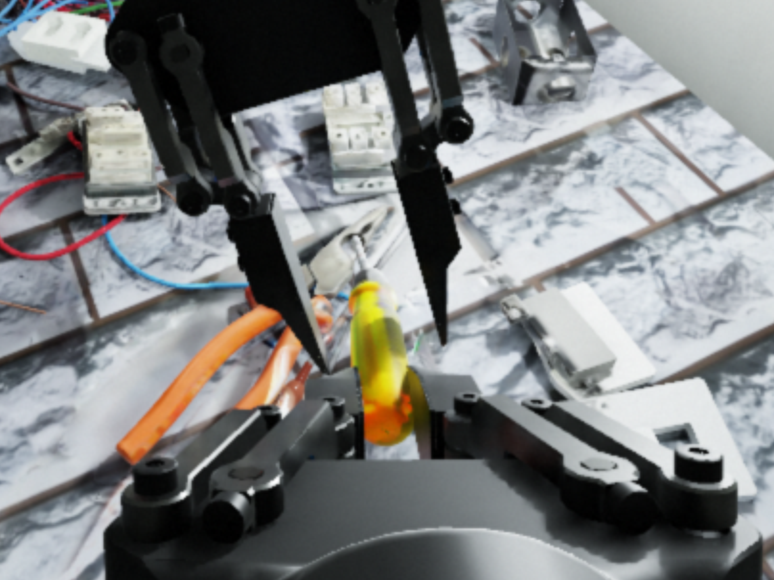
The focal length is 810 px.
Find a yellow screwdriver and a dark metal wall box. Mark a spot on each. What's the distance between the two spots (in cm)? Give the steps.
Yellow screwdriver: pixel (389, 427), depth ≈ 20.8 cm
Dark metal wall box: pixel (545, 83), depth ≈ 59.3 cm
Offset in the image plane ≈ 21.0 cm
Depth offset = 59.3 - 20.8 = 38.5 cm
Straight-line distance = √(offset in the image plane² + depth offset²) = √(21.0² + 38.5²) = 43.9 cm
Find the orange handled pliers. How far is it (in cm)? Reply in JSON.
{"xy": [171, 401], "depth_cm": 44.4}
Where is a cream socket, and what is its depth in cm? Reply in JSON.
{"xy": [112, 134], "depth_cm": 54.4}
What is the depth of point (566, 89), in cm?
61.6
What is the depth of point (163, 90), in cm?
21.8
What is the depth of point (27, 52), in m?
0.65
